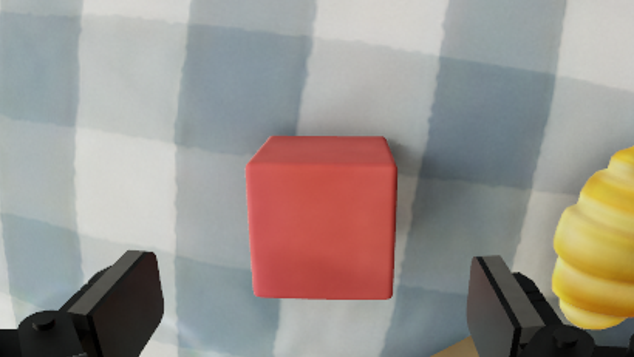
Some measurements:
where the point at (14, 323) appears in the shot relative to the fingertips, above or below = below
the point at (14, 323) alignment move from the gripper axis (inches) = left by 7.5, then down by 3.6
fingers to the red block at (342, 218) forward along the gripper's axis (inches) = 1.1
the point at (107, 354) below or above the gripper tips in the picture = below
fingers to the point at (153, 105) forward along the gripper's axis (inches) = 3.1
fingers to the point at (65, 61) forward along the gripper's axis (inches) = 3.1
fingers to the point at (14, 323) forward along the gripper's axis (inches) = 3.1
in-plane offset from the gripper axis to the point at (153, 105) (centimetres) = left by 7.6, then up by 3.8
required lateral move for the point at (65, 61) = left
